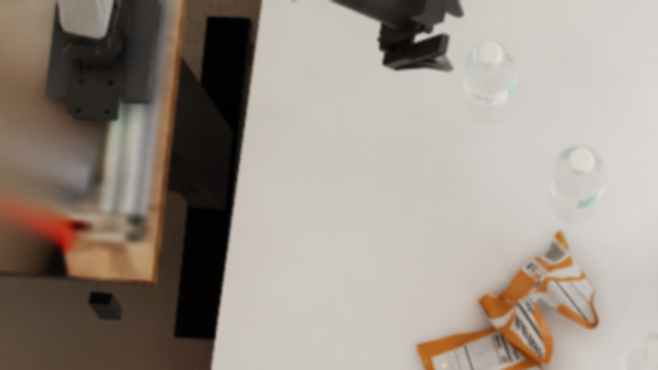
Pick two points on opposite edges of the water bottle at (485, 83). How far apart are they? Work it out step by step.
Physical span ≈ 6.5 cm
Edges: (463, 83), (517, 83)
Span in pixels = 517 − 463 = 54 px
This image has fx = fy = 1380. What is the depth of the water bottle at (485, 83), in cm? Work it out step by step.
Distance = focal length × physical span / span in pixels = 1380 × 6.5 / 54 = 166.1 cm
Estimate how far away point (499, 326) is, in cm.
168.3
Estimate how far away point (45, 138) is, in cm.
186.3
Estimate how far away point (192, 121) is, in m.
2.200
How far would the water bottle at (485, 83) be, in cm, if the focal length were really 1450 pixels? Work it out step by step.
Distance = focal length × physical span / span in pixels = 1450 × 6.5 / 54 = 174.5 cm
